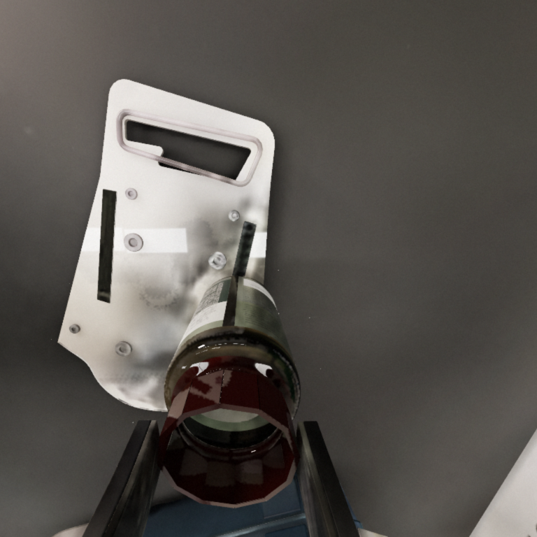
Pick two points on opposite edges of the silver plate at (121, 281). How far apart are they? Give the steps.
True size ≈ 27.6 cm
Edges: (141, 408), (203, 103)
Size in pixels = √((203 − 141)² + (408 − 103)²) = 311 px
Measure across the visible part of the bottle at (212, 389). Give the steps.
True size ≈ 5.9 cm
Edges: (164, 385), (300, 397)
Size in pixels = √((300 − 164)² + (397 − 385)²) = 137 px
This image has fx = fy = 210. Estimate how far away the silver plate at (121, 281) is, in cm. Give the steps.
Distance from the camera = focal length × true size / size in pixels = 210 × 27.6 / 311 = 18.6 cm
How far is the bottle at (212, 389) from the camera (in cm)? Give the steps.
Distance from the camera = focal length × true size / size in pixels = 210 × 5.9 / 137 = 9.0 cm
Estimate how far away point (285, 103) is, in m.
0.17
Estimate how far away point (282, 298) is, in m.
0.21
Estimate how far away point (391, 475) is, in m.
0.27
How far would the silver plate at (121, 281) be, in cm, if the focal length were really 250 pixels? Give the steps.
Distance from the camera = focal length × true size / size in pixels = 250 × 27.6 / 311 = 22.2 cm
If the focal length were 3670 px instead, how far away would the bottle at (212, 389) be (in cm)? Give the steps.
Distance from the camera = focal length × true size / size in pixels = 3670 × 5.9 / 137 = 158.1 cm
